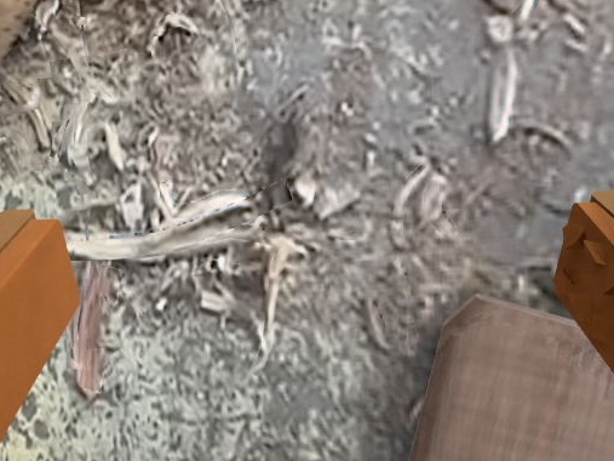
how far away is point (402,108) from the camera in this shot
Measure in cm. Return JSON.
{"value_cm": 13.9}
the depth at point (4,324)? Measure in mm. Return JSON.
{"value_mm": 49}
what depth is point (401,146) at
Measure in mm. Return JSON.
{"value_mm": 139}
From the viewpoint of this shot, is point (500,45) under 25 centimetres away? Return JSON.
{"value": true}
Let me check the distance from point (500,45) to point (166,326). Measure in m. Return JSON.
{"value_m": 0.118}
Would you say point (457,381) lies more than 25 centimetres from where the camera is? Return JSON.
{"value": false}
